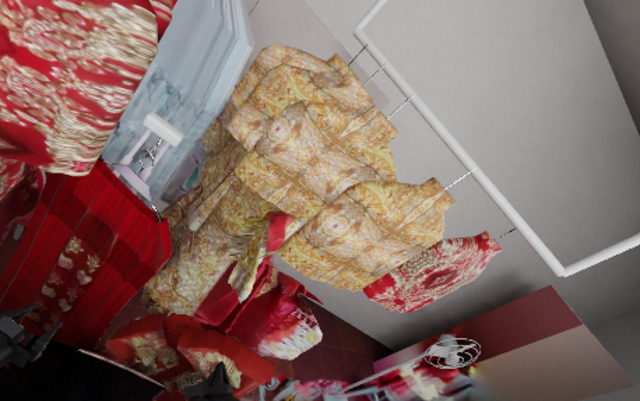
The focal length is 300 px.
Tell me the distance from the viewpoint to pixel x=92, y=137. (Unit: metres) Number only.
0.459

Tell me the distance from the viewpoint to the red garment @ x=281, y=308. (Unit: metres) Number only.
1.009

Tell me the distance from the viewpoint to pixel x=294, y=306. (Unit: metres) Number only.
1.014

Tell me the distance from the viewpoint to pixel x=162, y=348. (Unit: metres) Number only.
0.806

Tell me the distance from the viewpoint to pixel x=268, y=309. (Unit: metres) Number only.
1.028

Tell me the distance from the viewpoint to pixel x=408, y=214. (Unit: metres) Number only.
0.725

What's the camera depth reading for pixel x=10, y=275? (Unit: metres) Number only.
0.957

the depth at pixel x=333, y=259? (Unit: metres) Number only.
0.760

